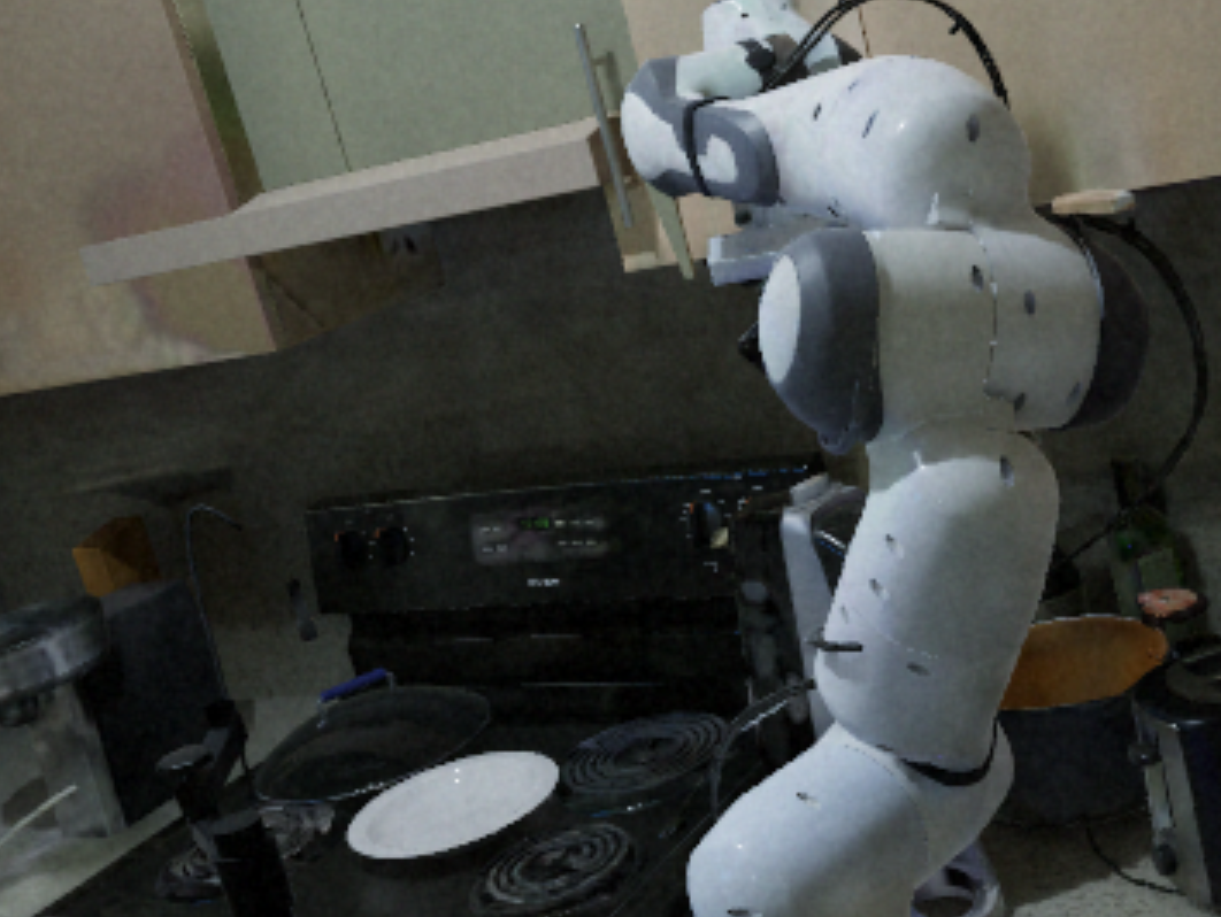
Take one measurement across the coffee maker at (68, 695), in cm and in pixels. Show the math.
Actual size ~ 32.0 cm
Edges: (50, 600), (97, 837)
Size in the image = sqrt((97 - 50)**2 + (837 - 600)**2) = 242 px
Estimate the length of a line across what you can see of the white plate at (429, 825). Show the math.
Actual size ~ 23.4 cm
Edges: (348, 843), (558, 774)
Size in the image = sqrt((558 - 348)**2 + (843 - 774)**2) = 221 px
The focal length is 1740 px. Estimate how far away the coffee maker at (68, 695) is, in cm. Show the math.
Distance = focal length * actual size / size in the image = 1740 * 32.0 / 242 = 230.1 cm
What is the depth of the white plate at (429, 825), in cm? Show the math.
Distance = focal length * actual size / size in the image = 1740 * 23.4 / 221 = 184.2 cm
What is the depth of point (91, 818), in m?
2.289
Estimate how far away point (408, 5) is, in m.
1.800
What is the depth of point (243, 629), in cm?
265.6
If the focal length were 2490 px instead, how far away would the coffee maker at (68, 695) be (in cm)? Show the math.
Distance = focal length * actual size / size in the image = 2490 * 32.0 / 242 = 329.3 cm
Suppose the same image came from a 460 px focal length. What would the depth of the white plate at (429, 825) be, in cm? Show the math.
Distance = focal length * actual size / size in the image = 460 * 23.4 / 221 = 48.7 cm
